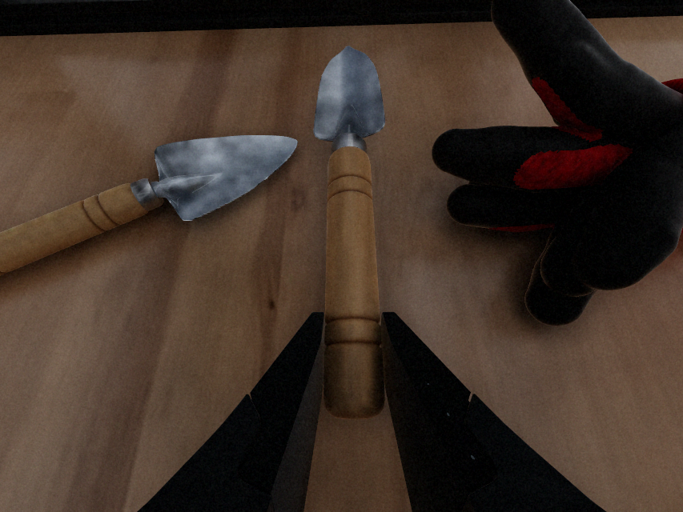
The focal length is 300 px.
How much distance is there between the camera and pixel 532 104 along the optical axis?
0.188 m

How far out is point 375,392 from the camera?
0.252ft

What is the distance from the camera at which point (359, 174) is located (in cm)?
10.7

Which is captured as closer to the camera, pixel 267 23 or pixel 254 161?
pixel 254 161

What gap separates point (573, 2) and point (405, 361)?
0.989 ft

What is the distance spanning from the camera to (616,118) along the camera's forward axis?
0.103m

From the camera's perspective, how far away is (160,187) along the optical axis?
14.8 cm

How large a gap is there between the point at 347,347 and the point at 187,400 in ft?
0.258

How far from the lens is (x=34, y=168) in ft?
0.553

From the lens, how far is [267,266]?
0.466 feet

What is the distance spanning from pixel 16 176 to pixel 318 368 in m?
0.210

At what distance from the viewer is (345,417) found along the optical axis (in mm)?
76

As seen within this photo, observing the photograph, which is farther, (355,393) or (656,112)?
(656,112)

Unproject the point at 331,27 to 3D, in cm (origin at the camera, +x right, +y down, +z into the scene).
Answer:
(-0.8, -16.9, 22.5)

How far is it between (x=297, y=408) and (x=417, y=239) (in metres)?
0.110

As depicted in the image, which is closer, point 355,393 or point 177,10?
point 355,393

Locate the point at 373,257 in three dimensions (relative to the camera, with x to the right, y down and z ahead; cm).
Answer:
(1.0, 0.0, 9.6)
